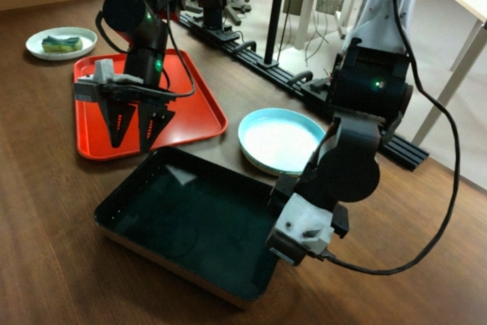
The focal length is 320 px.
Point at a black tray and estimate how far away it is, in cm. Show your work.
Pixel: (215, 203)
Edge pixels: (169, 270), (224, 166)
Span in the image = √((224 - 169)² + (270 - 166)²) = 118 px
Physical span ≈ 18.5 cm
Distance = focal length · physical span / span in the image = 320 · 18.5 / 118 = 50.2 cm
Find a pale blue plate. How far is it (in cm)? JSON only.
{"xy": [270, 137], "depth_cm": 66.2}
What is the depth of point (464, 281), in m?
0.463
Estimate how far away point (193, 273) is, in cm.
40.3
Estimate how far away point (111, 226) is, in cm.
48.9
